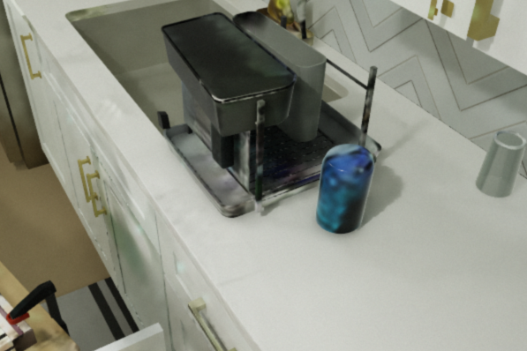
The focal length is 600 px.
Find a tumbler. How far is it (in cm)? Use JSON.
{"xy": [499, 164], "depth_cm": 105.6}
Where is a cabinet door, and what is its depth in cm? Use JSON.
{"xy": [77, 169], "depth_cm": 189.0}
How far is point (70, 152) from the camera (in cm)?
190.1
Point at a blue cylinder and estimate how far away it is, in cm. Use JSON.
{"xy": [347, 197], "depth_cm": 96.1}
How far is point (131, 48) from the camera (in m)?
1.87
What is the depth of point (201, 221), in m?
1.03
